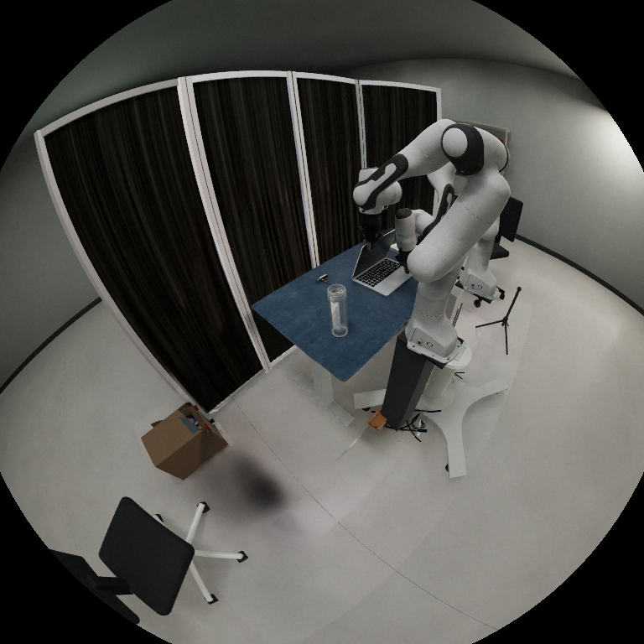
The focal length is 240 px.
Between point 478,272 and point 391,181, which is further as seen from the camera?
point 478,272

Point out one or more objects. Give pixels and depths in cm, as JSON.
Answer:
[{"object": "carton", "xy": [166, 443], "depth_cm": 101.9}, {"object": "clear jar", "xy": [340, 324], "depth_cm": 85.9}]

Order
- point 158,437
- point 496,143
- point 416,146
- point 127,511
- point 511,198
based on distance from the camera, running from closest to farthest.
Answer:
point 496,143 → point 416,146 → point 127,511 → point 158,437 → point 511,198

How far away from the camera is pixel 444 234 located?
0.533 meters

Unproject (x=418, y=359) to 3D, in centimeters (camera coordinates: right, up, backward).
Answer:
(35.4, -13.8, -85.0)

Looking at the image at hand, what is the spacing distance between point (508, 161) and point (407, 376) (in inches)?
33.19

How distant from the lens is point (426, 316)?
742 mm

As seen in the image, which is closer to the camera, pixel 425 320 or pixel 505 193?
pixel 505 193

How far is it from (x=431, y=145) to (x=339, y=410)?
1.368m

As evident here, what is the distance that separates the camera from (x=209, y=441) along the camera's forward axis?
45.47 inches

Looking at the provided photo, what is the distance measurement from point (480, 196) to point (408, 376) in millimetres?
731

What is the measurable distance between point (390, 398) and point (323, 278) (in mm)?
686

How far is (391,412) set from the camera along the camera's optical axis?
122.2 centimetres

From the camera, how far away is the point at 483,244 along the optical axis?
89.7 centimetres

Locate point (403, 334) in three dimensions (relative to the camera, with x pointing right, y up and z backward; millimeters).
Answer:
(303, -45, -871)

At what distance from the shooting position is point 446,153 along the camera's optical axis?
391mm

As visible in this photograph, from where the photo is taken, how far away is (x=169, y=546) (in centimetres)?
50.7

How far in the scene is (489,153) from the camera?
34.4cm
